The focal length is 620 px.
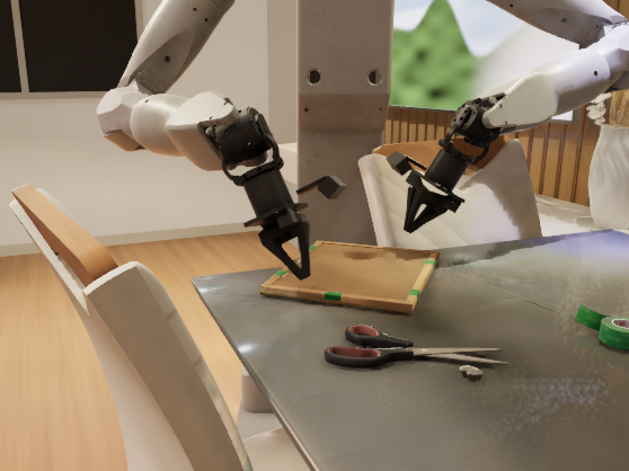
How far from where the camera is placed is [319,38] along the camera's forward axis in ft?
3.956

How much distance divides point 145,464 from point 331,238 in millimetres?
641

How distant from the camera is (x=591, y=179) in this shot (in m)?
1.578

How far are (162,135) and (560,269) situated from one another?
0.698 m

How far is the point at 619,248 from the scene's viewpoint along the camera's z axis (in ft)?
3.899

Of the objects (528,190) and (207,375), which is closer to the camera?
(207,375)

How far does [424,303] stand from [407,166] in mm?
264

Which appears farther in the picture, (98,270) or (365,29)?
(365,29)

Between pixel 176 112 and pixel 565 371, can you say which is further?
pixel 176 112

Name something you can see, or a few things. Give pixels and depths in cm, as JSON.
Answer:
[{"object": "white ribbed vase", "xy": [613, 150], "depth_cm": 151.8}, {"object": "green tape roll", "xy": [622, 331], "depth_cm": 75.1}]

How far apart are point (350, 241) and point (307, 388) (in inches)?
29.03

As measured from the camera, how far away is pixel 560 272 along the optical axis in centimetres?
104.7

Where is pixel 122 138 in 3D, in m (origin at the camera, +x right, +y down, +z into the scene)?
(-0.367, -0.186, 1.184)

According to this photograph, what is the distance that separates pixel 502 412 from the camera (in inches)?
24.15

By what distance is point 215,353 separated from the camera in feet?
8.400

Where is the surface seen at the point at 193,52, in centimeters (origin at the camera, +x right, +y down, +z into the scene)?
(-24.4, -36.8, 125.6)

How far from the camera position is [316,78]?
1294 mm

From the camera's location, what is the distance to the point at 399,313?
2.830 ft
